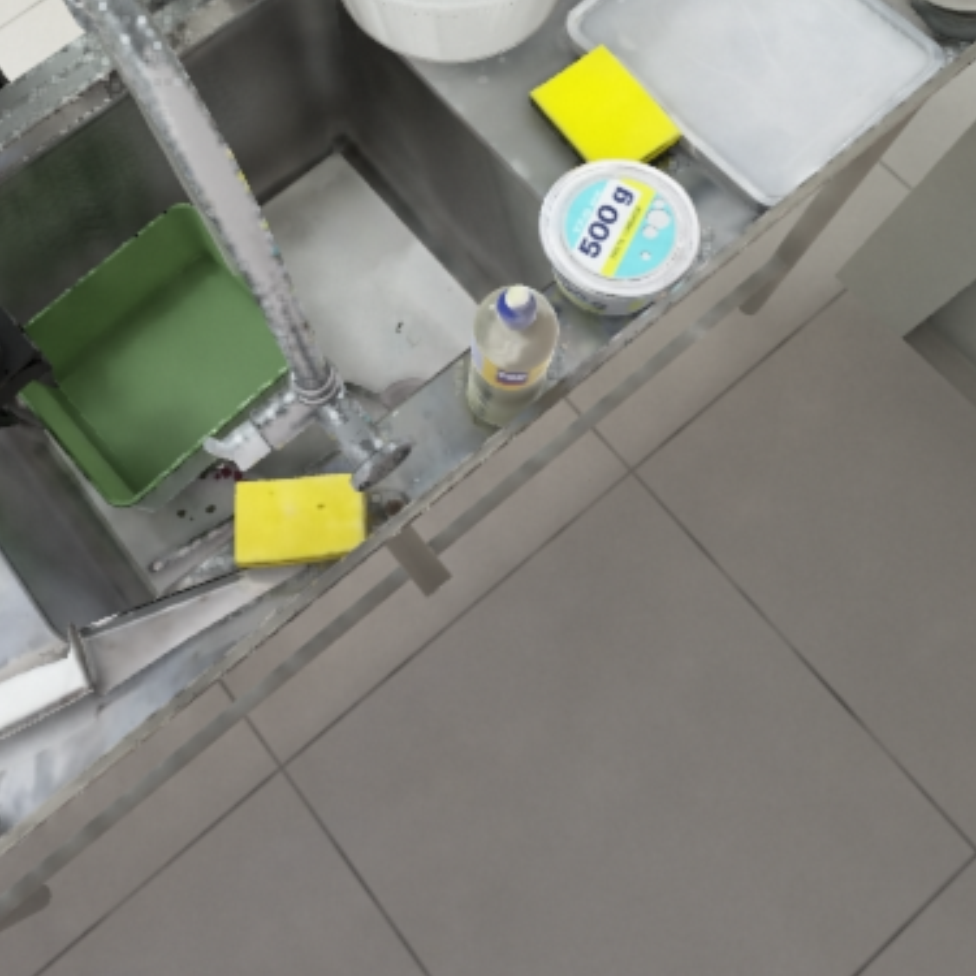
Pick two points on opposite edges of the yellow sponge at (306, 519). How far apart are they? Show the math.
Physical span: about 10.4 cm
Opposite edges: (234, 526), (363, 515)
Apparent span = sqrt((363 - 234)^2 + (526 - 515)^2) = 129 px
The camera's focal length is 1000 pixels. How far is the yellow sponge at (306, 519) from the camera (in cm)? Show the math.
Depth = focal length * physical span / apparent span = 1000 * 10.4 / 129 = 80.6 cm
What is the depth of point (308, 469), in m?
1.10
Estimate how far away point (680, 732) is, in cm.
158.5
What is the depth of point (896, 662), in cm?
159.9
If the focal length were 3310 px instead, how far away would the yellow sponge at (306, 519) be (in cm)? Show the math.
Depth = focal length * physical span / apparent span = 3310 * 10.4 / 129 = 266.9 cm
